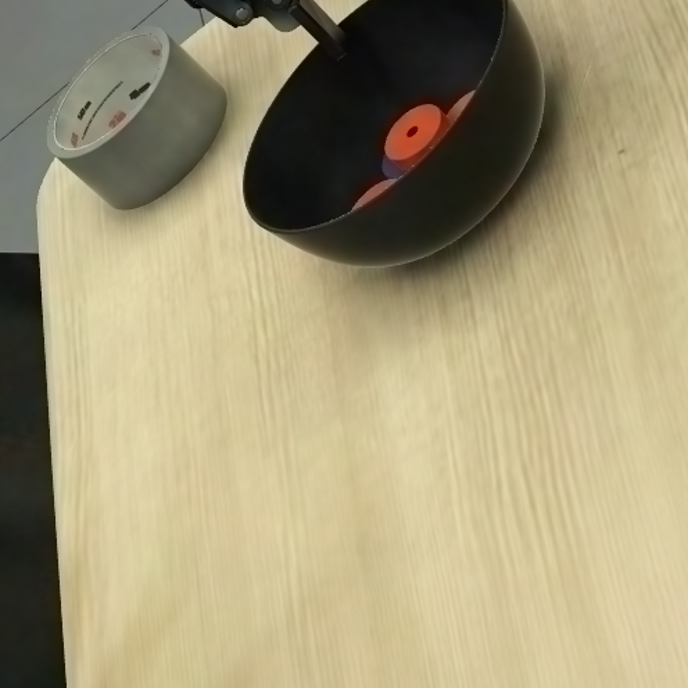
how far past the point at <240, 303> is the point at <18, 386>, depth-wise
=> roughly 0.41 m
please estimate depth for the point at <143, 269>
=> roughly 2.32 m
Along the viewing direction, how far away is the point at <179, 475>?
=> roughly 2.15 m
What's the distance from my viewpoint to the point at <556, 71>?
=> roughly 2.15 m
